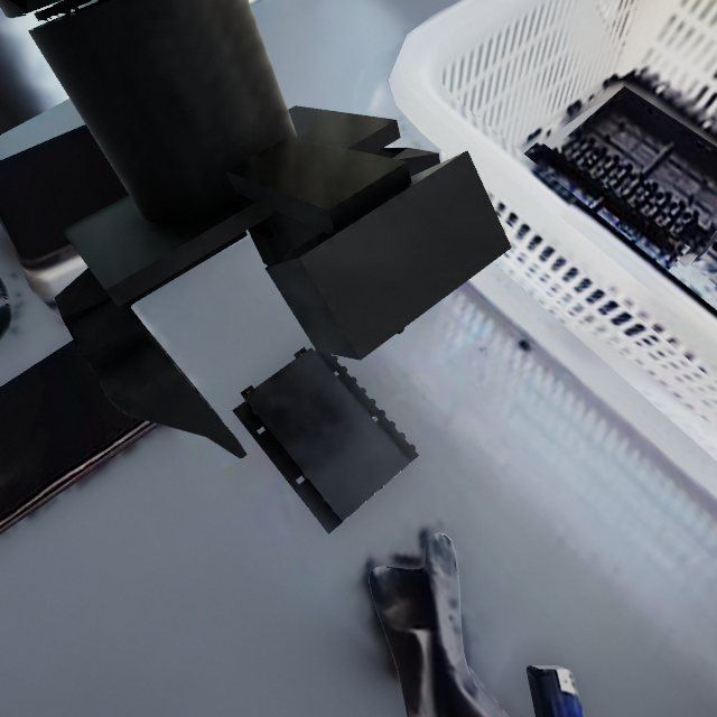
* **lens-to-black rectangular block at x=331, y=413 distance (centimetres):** 30
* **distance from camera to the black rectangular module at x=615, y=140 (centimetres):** 39
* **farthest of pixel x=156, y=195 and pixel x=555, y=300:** pixel x=555, y=300
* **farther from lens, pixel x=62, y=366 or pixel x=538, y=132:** pixel x=538, y=132
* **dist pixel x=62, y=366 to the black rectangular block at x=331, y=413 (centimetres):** 16
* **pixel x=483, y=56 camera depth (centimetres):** 30
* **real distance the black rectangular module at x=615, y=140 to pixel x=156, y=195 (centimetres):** 37
